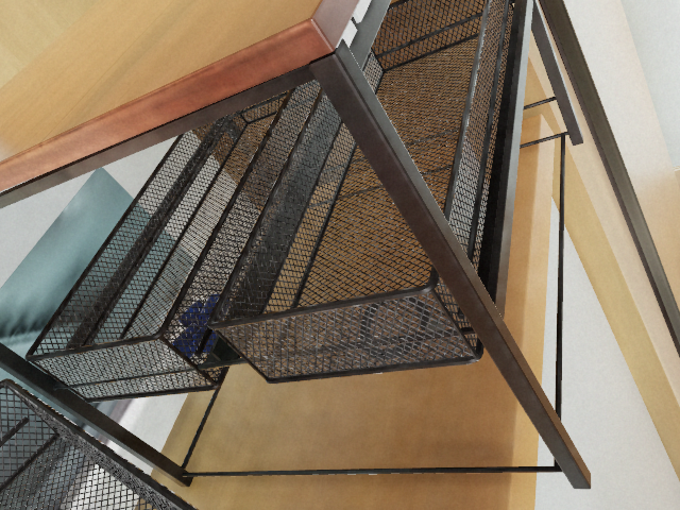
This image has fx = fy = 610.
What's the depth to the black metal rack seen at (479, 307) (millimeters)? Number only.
214
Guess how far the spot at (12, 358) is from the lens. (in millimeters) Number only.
361
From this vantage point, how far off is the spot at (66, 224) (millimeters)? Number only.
459
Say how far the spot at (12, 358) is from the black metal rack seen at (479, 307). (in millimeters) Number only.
286
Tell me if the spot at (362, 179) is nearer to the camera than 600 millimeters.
yes
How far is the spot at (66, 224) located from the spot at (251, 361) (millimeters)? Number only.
242
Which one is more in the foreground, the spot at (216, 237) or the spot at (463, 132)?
spot at (463, 132)
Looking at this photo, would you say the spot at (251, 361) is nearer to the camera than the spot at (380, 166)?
no
